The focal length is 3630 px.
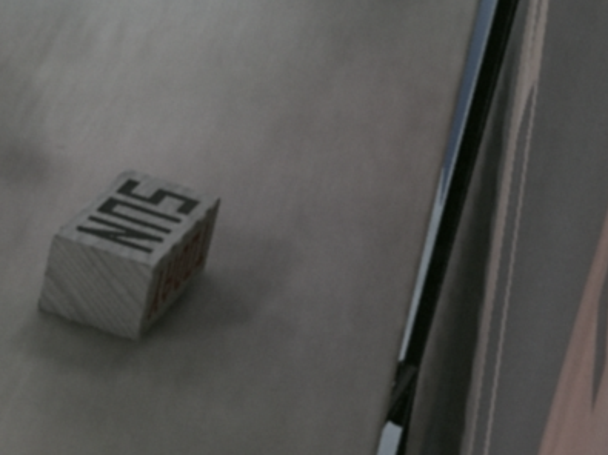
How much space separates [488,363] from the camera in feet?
5.63

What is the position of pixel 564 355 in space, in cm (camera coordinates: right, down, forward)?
(8.9, 4.4, 124.6)

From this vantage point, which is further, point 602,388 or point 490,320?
point 490,320

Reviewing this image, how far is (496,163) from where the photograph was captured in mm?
2177

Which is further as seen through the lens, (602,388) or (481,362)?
(481,362)

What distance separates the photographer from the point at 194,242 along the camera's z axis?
178.4cm

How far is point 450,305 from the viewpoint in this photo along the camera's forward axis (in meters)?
2.33

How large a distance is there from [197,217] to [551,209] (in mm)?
303

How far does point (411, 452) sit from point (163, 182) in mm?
591

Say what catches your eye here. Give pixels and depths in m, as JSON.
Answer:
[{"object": "calendar", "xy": [136, 243], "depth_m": 1.733}]

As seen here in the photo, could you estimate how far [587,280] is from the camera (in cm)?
122.7

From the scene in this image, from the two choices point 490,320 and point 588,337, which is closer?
point 588,337

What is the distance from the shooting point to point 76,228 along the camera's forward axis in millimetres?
1734

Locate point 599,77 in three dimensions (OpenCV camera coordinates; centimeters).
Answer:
(11.6, -5.9, 142.6)

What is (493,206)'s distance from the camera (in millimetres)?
2084

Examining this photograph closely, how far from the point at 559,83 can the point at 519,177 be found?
16.5 centimetres

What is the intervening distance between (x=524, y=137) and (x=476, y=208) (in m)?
0.38

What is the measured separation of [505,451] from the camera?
56.21 inches
